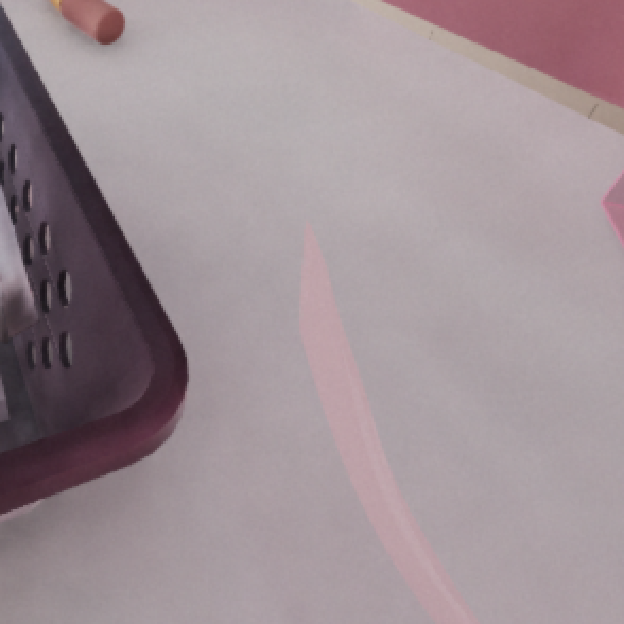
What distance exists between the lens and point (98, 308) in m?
0.10

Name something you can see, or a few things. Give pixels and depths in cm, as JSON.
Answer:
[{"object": "small bottle", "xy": [94, 9], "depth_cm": 24.4}]

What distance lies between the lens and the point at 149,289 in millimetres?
92

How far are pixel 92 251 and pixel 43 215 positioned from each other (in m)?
0.03

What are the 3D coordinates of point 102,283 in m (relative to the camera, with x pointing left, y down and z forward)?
(0.035, -0.004, 0.096)

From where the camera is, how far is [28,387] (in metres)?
0.14

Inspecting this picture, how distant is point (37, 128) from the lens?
113 millimetres

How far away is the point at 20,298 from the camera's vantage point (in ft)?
0.37

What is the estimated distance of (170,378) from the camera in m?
0.08

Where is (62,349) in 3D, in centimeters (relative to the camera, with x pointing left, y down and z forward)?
(5.1, 0.8, 11.6)

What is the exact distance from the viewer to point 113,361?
0.10m

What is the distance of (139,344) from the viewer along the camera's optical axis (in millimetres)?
88
